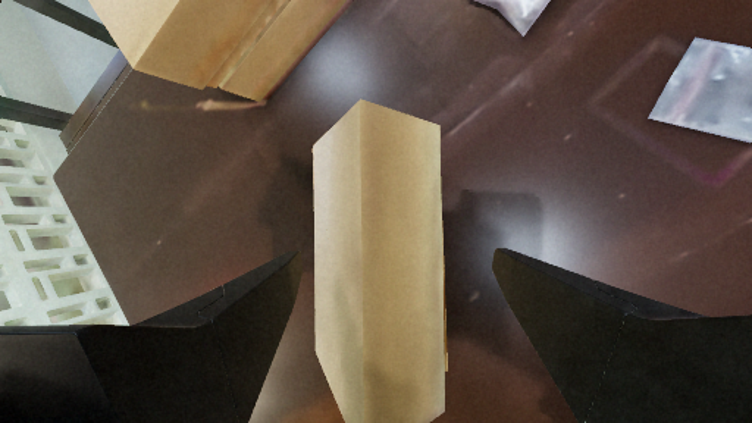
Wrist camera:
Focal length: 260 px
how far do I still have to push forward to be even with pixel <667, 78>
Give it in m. 0.073 meters ahead.
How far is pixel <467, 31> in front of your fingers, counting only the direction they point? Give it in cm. 11.9 centimeters or so.
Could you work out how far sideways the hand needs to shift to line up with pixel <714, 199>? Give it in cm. 18.6 centimeters to the right, approximately.
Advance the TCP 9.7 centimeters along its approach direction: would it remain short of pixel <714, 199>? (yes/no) No
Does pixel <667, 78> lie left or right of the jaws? It's right for pixel <667, 78>.
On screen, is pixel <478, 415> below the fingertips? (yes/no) Yes.
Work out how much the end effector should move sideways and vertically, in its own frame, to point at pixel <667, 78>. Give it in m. Go 0.165 meters to the right and 0.079 meters up.
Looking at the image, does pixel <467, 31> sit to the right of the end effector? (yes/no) Yes
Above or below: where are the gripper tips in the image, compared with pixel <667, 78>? In the image, the gripper tips are below pixel <667, 78>.
